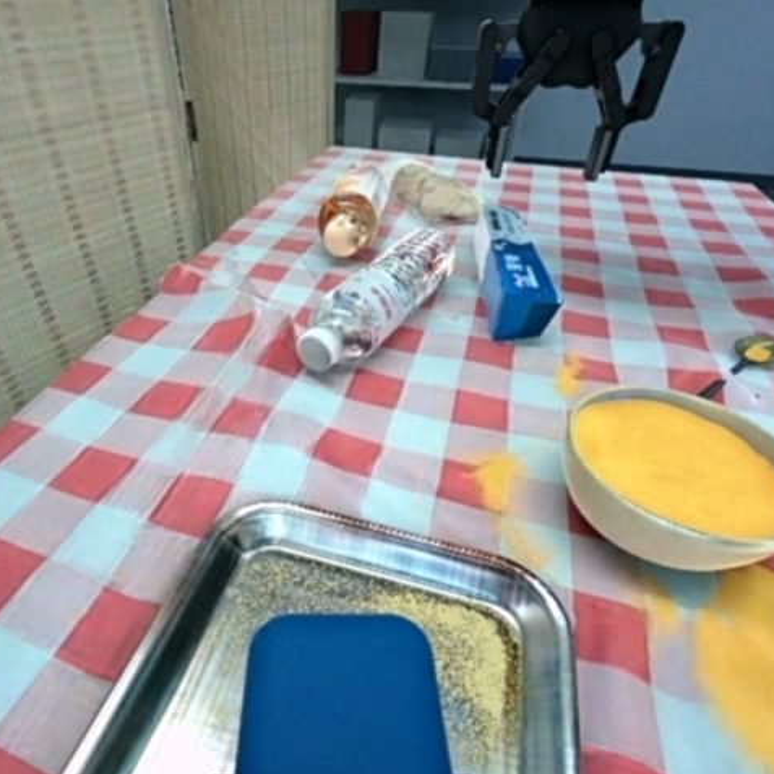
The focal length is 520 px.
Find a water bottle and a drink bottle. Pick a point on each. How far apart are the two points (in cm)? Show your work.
Water bottle: pixel (361, 317), depth ≈ 38.5 cm
Drink bottle: pixel (351, 195), depth ≈ 54.5 cm
Gap in the image plane ≈ 16.0 cm
Depth gap = 54.5 − 38.5 = 16.0 cm
Total distance = √(gap in the image plane² + depth gap²) = √(16.0² + 16.0²) = 22.6 cm
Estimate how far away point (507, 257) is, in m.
0.473
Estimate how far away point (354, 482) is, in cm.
31.6
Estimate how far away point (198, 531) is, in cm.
28.8
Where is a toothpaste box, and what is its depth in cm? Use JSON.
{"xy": [505, 234], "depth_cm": 51.4}
